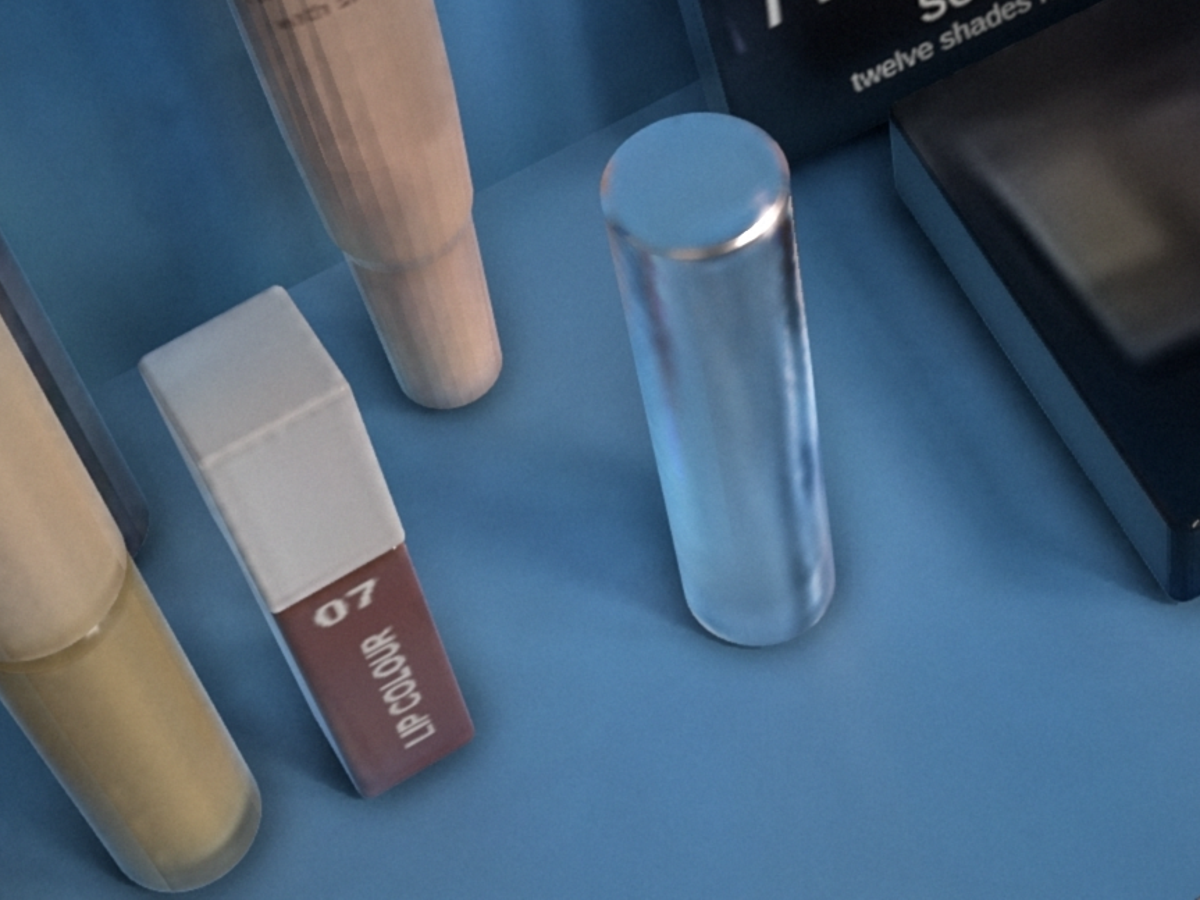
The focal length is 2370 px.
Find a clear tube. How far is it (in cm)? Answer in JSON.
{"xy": [730, 232], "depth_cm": 21.3}
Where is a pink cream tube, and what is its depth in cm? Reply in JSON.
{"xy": [351, 9], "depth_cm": 23.8}
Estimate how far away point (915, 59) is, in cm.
30.7
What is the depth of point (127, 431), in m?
0.304
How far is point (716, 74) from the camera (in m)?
0.296
